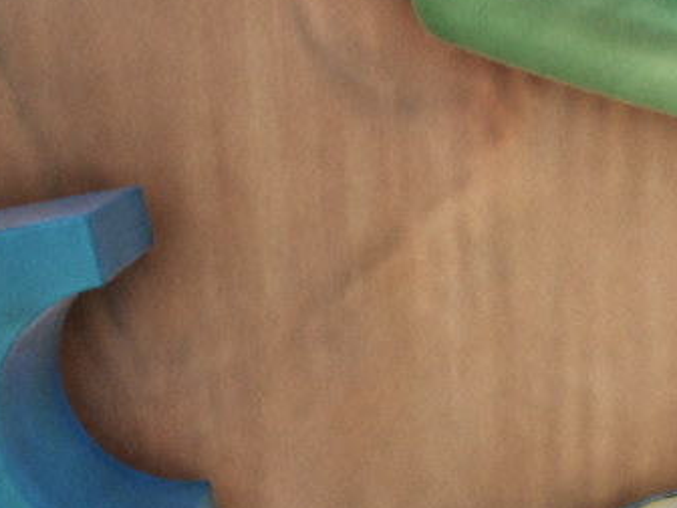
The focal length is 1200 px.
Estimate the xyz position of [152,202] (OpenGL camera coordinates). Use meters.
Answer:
(-0.030, 0.008, -0.195)

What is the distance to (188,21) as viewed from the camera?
0.616 feet

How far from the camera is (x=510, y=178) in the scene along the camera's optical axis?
187 millimetres

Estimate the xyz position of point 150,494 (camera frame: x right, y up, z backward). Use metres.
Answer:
(-0.030, -0.039, -0.197)

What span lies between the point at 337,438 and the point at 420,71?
62mm

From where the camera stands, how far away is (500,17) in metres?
0.164

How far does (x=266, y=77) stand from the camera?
0.188 metres

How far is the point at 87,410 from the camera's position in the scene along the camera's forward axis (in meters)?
0.203

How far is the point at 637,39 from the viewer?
0.161 meters

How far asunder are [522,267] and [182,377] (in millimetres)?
59

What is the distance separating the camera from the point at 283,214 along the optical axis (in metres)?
0.193

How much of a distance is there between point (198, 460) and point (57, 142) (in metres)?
0.057

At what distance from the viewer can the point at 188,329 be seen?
19.8 cm
